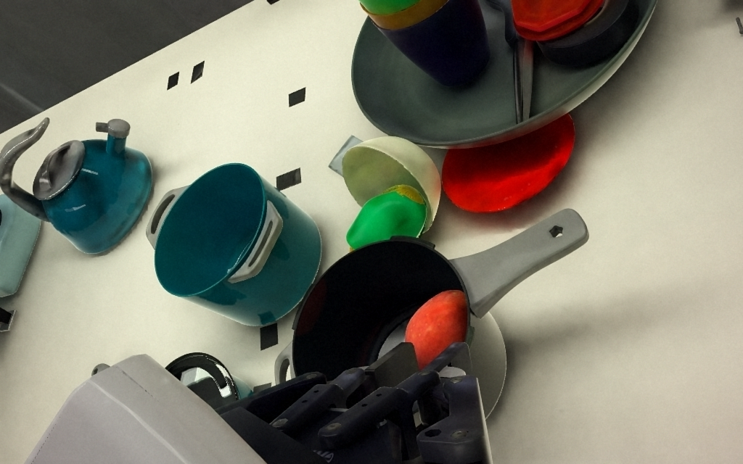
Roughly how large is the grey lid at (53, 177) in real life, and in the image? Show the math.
Physical size ≈ 7.3 cm
Opposite edges: (39, 199), (78, 140)
Size in pixels = √((78 - 39)² + (199 - 140)²) = 71 px
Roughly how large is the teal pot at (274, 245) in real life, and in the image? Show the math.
Physical size ≈ 10.8 cm
Opposite edges: (187, 301), (280, 190)
Size in pixels = √((280 - 187)² + (301 - 190)²) = 145 px
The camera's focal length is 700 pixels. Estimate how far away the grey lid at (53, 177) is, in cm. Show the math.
Depth = focal length × physical size / size in pixels = 700 × 7.3 / 71 = 72.0 cm
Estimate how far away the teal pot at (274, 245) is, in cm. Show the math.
Depth = focal length × physical size / size in pixels = 700 × 10.8 / 145 = 52.1 cm
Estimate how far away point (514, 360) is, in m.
0.44
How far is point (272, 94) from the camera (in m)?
0.71
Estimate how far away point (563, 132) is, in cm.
47.5
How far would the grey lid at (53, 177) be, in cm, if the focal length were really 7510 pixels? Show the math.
Depth = focal length × physical size / size in pixels = 7510 × 7.3 / 71 = 772.2 cm
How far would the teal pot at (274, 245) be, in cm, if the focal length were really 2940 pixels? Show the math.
Depth = focal length × physical size / size in pixels = 2940 × 10.8 / 145 = 219.0 cm
